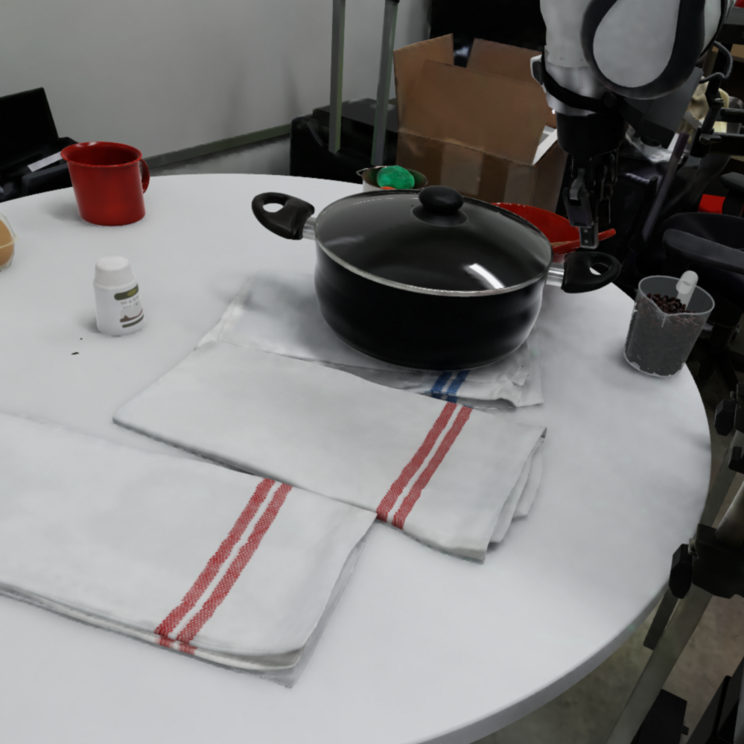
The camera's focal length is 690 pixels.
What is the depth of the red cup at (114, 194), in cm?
91.0
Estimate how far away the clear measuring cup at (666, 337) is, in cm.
77.2
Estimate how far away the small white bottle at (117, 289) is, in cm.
66.4
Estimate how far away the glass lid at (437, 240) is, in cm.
71.7
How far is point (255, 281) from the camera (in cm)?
79.8
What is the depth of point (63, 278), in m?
0.755
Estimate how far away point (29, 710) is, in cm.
38.3
